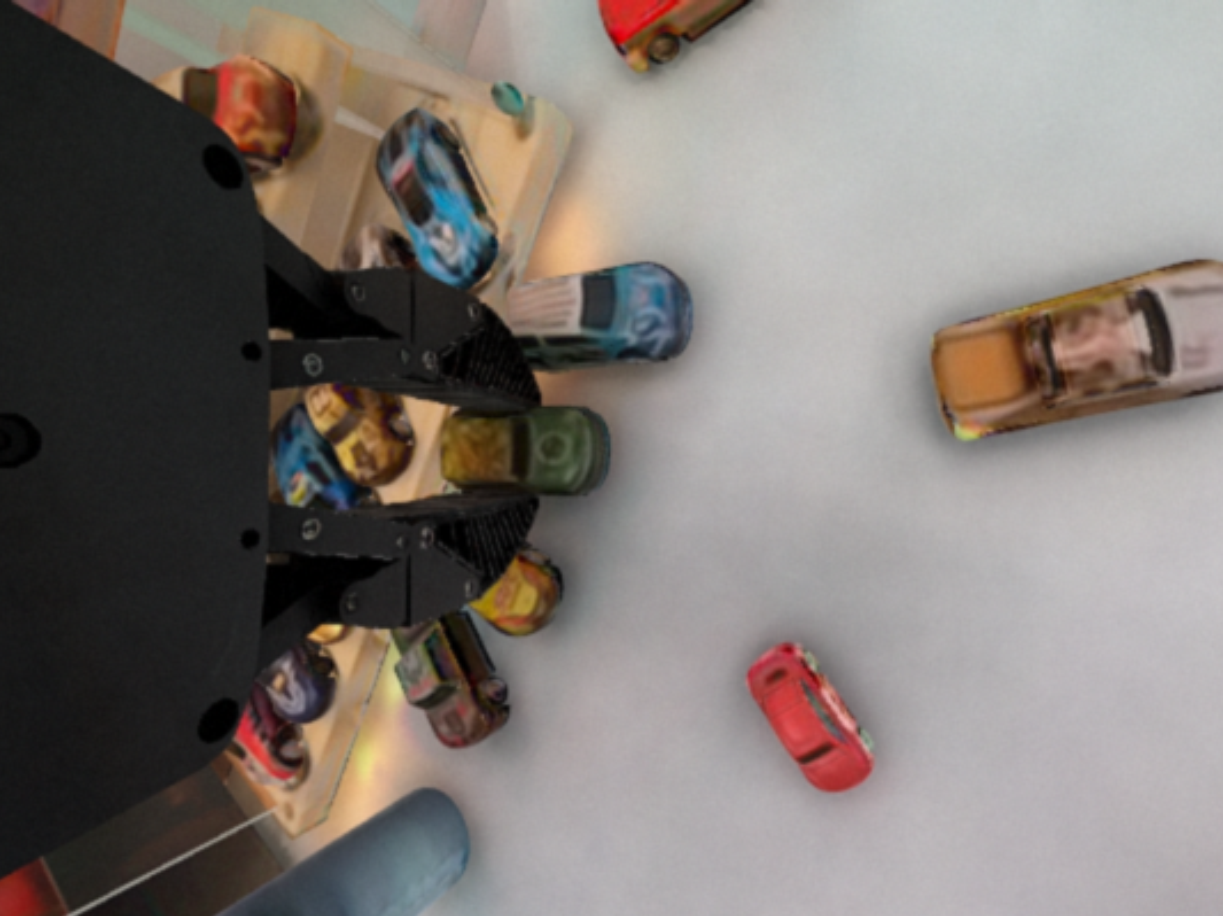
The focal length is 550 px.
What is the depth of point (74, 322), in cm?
5.4
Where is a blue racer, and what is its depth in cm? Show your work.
Position in the image: (418, 175)
Endpoints: (399, 118), (475, 284)
Size in pixels = √((475 − 399)² + (284 − 118)²) = 183 px
True size ≈ 6.4 cm
Distance from the camera = focal length × true size / size in pixels = 550 × 6.4 / 183 = 19.2 cm
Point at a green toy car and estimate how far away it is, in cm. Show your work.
Position in the image: (533, 451)
Endpoints: (438, 451), (610, 451)
Size in pixels = 610 − 438 = 172 px
True size ≈ 6.1 cm
Distance from the camera = focal length × true size / size in pixels = 550 × 6.1 / 172 = 19.5 cm
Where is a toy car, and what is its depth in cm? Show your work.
Position in the image: (606, 311)
Endpoints: (594, 271), (603, 366)
Size in pixels = √((603 − 594)² + (366 − 271)²) = 95 px
True size ≈ 3.0 cm
Distance from the camera = focal length × true size / size in pixels = 550 × 3.0 / 95 = 17.4 cm
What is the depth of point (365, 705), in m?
0.247
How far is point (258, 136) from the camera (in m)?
0.169
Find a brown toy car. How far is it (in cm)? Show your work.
Position in the image: (1075, 368)
Endpoints: (1086, 289), (1111, 413)
Size in pixels = √((1111 − 1086)² + (413 − 289)²) = 126 px
True size ≈ 2.8 cm
Distance from the camera = focal length × true size / size in pixels = 550 × 2.8 / 126 = 12.2 cm
